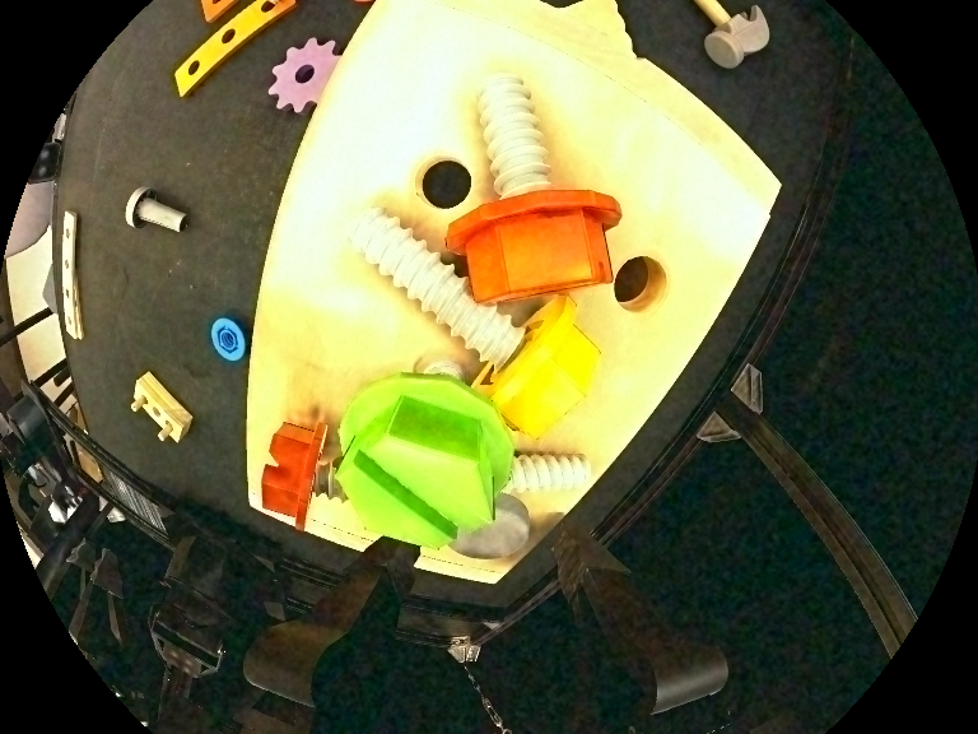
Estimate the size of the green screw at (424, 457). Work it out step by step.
Actual size ≈ 2.8 cm
Opposite edges: (383, 377), (459, 526)
Size in pixels = √((459 - 383)² + (526 - 377)²) = 167 px
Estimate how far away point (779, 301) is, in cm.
19.8
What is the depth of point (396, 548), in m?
0.098
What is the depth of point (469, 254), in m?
0.062
